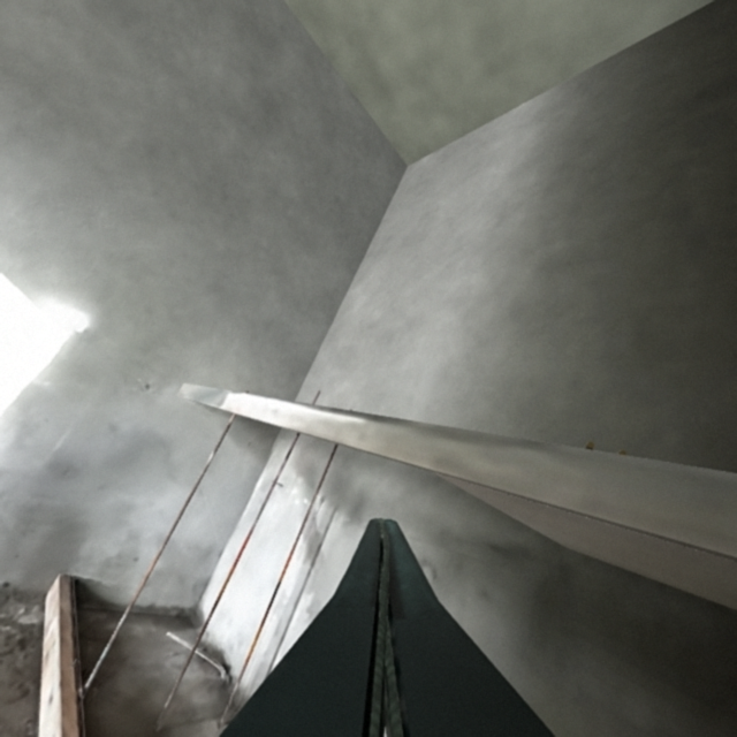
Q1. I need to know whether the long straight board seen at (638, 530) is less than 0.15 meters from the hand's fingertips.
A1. nope

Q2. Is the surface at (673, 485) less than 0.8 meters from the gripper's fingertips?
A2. yep

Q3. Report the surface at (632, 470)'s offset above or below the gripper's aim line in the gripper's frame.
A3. 0.124 meters down

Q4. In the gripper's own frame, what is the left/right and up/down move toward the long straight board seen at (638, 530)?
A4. 0.229 meters to the right, 0.161 meters down

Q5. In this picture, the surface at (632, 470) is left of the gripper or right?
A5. right

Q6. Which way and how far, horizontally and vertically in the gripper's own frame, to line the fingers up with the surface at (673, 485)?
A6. 0.255 meters to the right, 0.122 meters down

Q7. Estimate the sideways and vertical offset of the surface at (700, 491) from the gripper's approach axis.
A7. 0.266 meters to the right, 0.118 meters down

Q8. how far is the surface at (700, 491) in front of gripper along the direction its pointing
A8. about 0.177 meters

